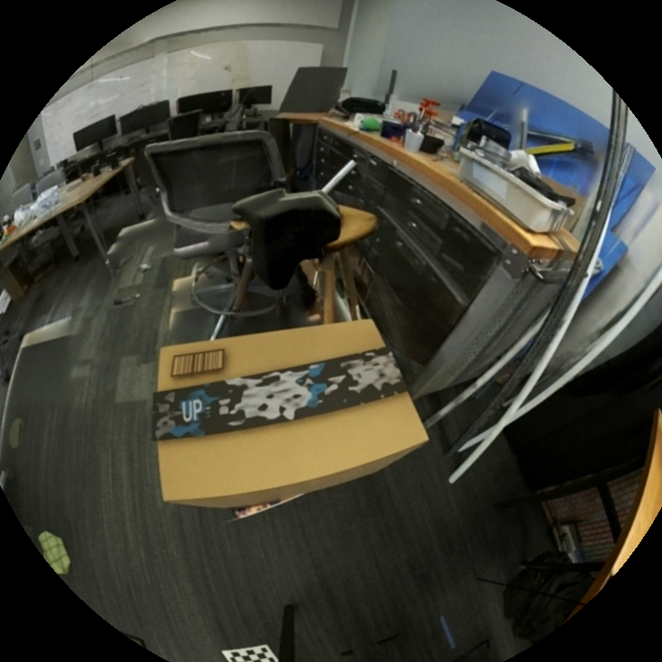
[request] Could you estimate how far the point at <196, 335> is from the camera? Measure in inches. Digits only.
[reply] 50.6
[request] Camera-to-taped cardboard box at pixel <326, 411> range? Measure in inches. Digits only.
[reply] 11.4
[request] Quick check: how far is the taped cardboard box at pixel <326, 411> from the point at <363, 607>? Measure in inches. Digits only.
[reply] 40.6
